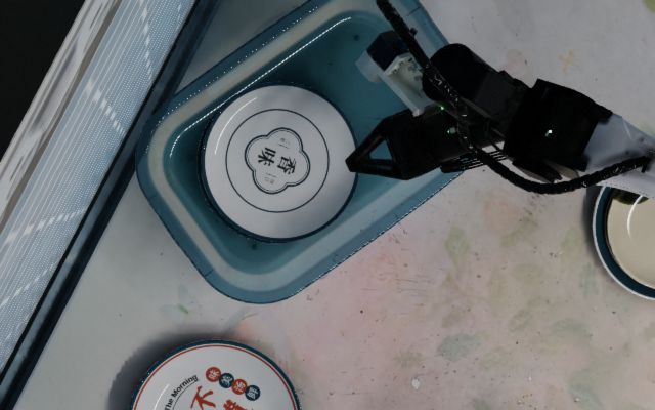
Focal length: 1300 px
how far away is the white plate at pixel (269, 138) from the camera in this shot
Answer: 1.48 m
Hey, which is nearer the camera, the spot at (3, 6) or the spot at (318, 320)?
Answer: the spot at (318, 320)
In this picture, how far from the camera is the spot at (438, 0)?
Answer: 1.52 m
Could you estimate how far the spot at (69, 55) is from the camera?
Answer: 0.56 m
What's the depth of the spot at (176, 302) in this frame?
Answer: 1.49 m
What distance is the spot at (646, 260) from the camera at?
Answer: 1.54 m
